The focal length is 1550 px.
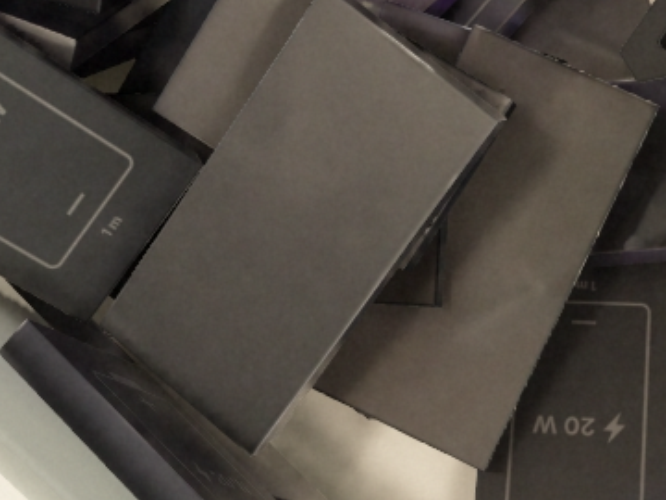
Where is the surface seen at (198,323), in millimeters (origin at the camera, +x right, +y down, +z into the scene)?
(-60, 33, 694)

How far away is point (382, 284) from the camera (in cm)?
66.7

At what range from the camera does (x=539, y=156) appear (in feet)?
2.374

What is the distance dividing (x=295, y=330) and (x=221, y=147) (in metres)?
0.086

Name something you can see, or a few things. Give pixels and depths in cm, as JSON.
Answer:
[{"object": "flat dark grey slab", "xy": [300, 171], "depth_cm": 66.8}]

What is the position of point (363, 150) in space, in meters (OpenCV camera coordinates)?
(0.013, -0.042, 0.657)

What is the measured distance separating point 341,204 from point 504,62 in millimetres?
121

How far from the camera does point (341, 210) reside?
66.4cm

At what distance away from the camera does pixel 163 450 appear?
605 millimetres

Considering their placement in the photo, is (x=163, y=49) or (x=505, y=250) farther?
(x=163, y=49)

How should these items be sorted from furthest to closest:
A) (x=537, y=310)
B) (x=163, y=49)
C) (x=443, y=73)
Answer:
(x=163, y=49) → (x=537, y=310) → (x=443, y=73)

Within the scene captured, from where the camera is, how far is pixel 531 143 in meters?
0.724

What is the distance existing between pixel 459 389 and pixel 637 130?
0.145m

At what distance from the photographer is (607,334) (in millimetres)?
766

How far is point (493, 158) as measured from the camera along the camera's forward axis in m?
0.727

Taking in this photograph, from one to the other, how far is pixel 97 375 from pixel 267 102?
13.8 centimetres

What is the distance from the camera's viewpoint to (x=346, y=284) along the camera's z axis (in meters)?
0.667
